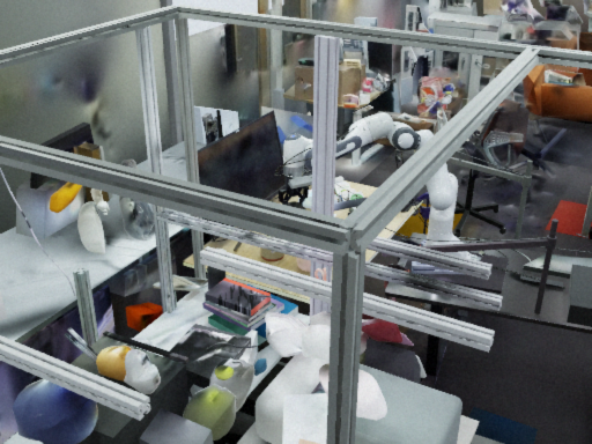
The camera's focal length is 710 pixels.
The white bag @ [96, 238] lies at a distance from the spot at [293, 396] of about 1.3 m.
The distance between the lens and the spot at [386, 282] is 3.4 m.
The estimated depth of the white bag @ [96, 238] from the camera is 3.2 m.
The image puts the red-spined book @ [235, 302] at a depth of 2.8 m.
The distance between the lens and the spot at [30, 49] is 2.1 m.
